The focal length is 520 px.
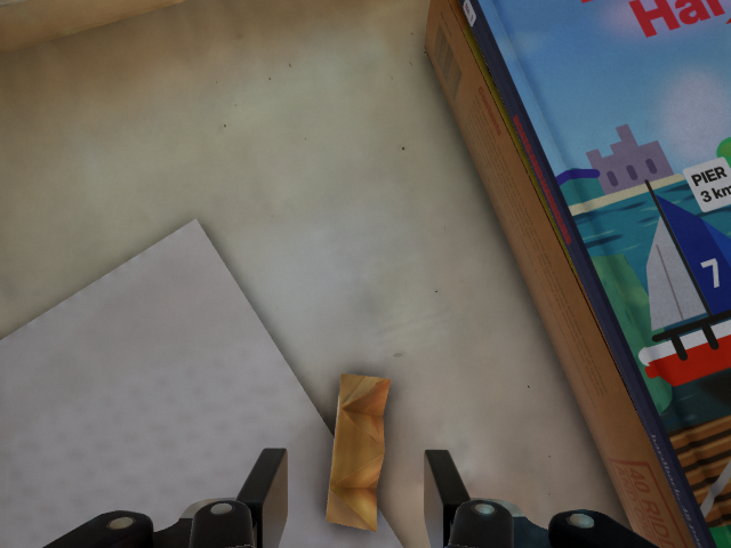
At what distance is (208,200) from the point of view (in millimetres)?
268

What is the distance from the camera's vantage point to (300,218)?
0.869 feet

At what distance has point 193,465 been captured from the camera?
23.7cm

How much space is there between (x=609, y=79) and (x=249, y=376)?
199mm

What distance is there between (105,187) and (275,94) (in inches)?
3.98

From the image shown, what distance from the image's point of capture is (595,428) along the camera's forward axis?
22.8 cm

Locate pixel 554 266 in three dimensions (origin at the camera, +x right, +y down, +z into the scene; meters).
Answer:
(0.077, -0.003, 0.215)

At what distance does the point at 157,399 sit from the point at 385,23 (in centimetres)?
22.8

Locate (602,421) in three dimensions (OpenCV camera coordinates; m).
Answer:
(0.098, 0.061, 0.217)

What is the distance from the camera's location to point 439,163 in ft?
0.89

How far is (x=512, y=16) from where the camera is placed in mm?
216

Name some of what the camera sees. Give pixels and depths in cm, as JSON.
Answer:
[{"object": "orange-brown block", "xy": [371, 396], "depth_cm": 22.8}]

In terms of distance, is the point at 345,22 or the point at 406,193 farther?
the point at 345,22

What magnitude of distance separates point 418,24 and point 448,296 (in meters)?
0.15

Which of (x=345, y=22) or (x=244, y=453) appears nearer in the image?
(x=244, y=453)

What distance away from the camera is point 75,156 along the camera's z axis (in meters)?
0.28

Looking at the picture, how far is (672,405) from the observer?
0.18 meters

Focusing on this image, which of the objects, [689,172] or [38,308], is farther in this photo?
[38,308]
